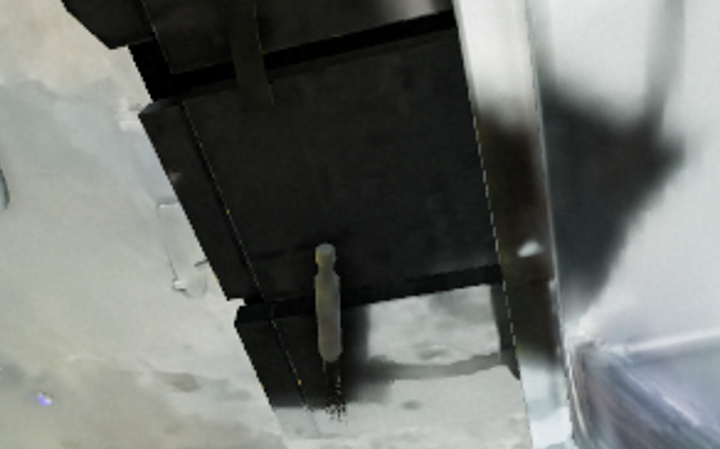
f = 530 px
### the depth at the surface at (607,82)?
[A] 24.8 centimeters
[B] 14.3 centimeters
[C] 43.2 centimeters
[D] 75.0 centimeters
B

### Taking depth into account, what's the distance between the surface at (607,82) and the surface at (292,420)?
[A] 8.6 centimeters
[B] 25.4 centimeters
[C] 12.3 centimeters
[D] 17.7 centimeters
D

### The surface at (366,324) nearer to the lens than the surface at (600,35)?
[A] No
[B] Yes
A

